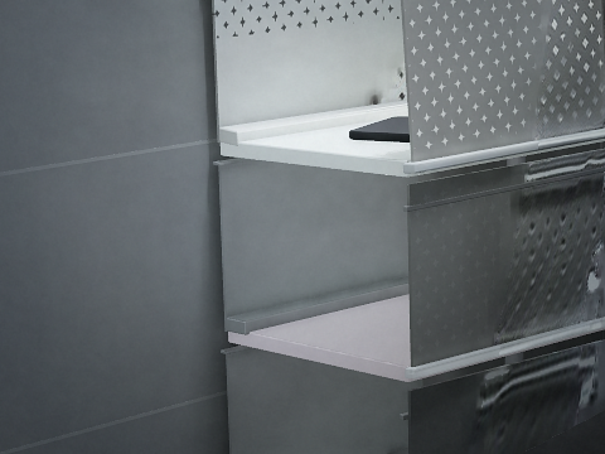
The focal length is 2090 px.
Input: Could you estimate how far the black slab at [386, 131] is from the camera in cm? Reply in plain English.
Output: The black slab at [386, 131] is at a depth of 234 cm.
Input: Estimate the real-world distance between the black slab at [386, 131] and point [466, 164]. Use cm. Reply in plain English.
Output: The distance from the black slab at [386, 131] to point [466, 164] is 13 cm.
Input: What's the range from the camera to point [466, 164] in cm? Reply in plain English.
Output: The depth at point [466, 164] is 225 cm.
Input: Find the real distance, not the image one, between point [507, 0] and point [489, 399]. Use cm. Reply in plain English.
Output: The vector from point [507, 0] to point [489, 399] has a length of 44 cm.
